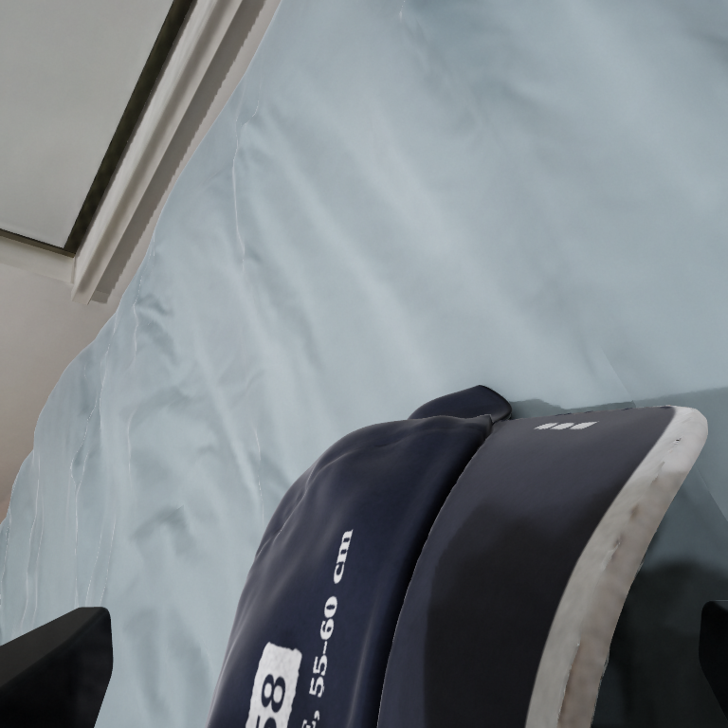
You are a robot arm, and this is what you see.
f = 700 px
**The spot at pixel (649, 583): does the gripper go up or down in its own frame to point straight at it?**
In the gripper's own frame, pointing straight at the spot at pixel (649, 583) requires the gripper to move down.

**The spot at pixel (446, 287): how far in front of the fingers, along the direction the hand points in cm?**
It's 19.9 cm.

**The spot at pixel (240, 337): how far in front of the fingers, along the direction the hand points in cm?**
It's 38.1 cm.

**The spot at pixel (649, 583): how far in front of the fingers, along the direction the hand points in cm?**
It's 7.5 cm.

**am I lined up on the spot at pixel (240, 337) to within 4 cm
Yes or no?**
no

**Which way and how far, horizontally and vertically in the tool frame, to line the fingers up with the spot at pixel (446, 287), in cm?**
It's 3.2 cm to the right and 4.0 cm up in the gripper's frame.

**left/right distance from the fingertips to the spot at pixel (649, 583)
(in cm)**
7.0 cm to the right or so.

